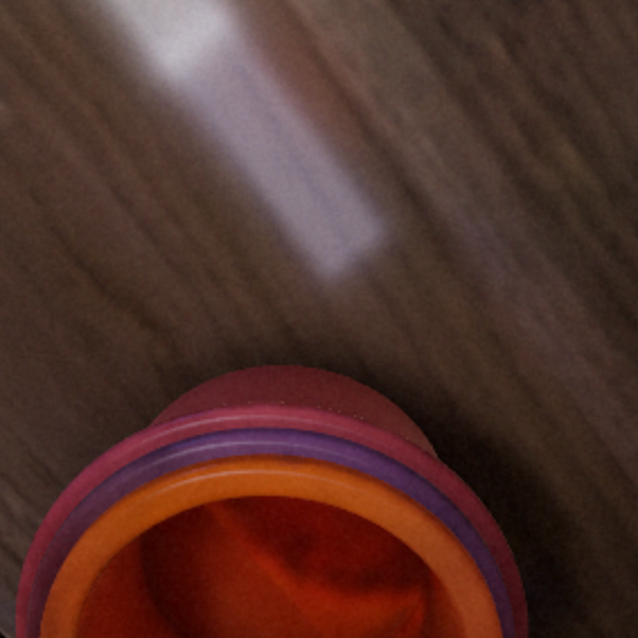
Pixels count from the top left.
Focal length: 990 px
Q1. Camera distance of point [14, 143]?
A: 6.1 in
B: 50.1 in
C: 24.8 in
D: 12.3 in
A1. A: 6.1 in

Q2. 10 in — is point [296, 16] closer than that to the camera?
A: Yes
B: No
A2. A: Yes

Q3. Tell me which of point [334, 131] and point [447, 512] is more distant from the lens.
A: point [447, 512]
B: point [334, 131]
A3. B: point [334, 131]

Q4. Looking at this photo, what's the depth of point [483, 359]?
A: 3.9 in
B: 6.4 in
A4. B: 6.4 in

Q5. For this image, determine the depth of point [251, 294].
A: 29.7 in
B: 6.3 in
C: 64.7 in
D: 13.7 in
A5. B: 6.3 in

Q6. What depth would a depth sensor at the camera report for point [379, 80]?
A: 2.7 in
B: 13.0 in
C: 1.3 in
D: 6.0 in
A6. D: 6.0 in

